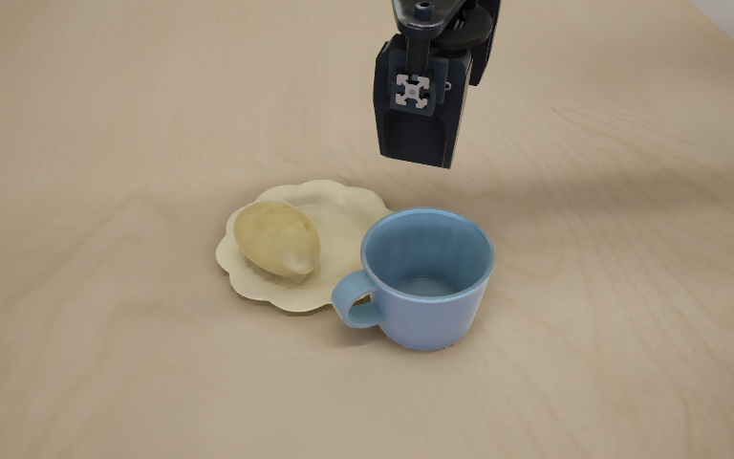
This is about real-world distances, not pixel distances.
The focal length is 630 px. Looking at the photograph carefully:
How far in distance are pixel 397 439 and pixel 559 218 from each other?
16.0 cm

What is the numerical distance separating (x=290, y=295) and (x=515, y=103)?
225mm

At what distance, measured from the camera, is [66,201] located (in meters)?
0.365

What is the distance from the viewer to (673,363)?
273 mm

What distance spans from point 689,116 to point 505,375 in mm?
253

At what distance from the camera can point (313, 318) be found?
29.6cm

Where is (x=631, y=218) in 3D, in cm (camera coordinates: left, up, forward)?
(-14.4, 0.6, 34.3)

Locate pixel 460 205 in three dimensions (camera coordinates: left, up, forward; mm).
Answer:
(-52, 14, 355)

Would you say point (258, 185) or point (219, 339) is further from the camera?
point (258, 185)

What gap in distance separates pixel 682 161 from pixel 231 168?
0.897ft

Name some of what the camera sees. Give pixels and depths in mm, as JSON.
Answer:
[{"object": "blue cup", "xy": [410, 292], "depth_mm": 305}, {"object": "yellow potato", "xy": [295, 251], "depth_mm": 291}]

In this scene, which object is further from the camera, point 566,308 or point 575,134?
point 575,134

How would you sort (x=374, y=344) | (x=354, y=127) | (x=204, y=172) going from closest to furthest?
(x=374, y=344) → (x=204, y=172) → (x=354, y=127)

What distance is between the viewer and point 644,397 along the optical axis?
261mm

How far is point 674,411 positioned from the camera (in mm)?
256

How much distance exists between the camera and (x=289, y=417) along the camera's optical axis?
0.258 m

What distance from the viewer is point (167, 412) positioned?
261 mm

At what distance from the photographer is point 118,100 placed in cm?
44.7
